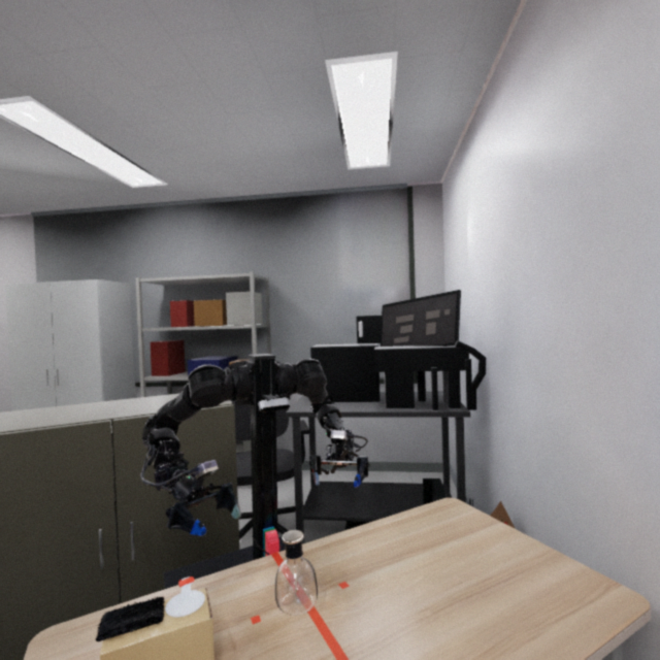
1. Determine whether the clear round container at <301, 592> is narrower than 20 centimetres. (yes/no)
Yes
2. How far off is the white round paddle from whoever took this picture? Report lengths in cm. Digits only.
75.1
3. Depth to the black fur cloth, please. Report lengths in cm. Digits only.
68.3
